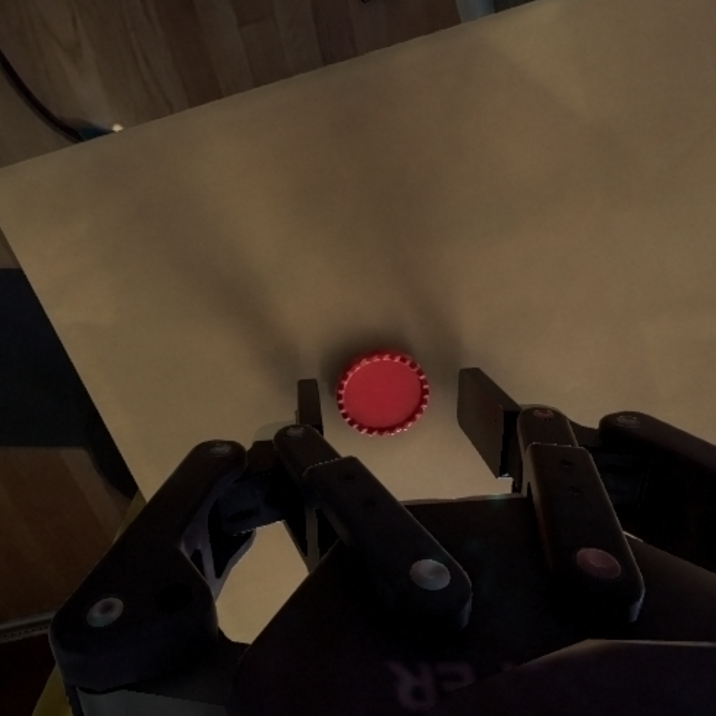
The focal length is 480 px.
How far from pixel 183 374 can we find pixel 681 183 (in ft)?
0.560

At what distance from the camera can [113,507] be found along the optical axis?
107.7 centimetres

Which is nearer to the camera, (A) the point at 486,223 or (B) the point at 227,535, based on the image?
(B) the point at 227,535

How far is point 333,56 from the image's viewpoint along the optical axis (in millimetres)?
766

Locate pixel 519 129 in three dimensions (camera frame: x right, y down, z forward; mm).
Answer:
(46, -66, 145)

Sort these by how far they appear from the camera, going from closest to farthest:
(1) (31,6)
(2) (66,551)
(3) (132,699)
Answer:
(3) (132,699) < (1) (31,6) < (2) (66,551)

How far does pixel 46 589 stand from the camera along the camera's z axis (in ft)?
3.801

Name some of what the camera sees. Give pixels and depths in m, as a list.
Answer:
- red disc [382,407]: 0.173 m

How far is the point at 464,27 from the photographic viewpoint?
13.2cm

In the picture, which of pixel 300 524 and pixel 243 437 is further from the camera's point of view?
pixel 243 437

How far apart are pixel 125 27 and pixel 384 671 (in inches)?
36.47

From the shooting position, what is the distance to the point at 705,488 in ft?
0.347

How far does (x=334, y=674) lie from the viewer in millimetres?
63

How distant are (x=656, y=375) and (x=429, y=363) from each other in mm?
84

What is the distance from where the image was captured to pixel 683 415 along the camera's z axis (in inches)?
7.65

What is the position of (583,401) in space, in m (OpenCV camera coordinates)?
(0.083, 0.016, 0.187)

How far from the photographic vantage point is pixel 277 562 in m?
0.205

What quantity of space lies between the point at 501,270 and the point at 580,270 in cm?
2.6
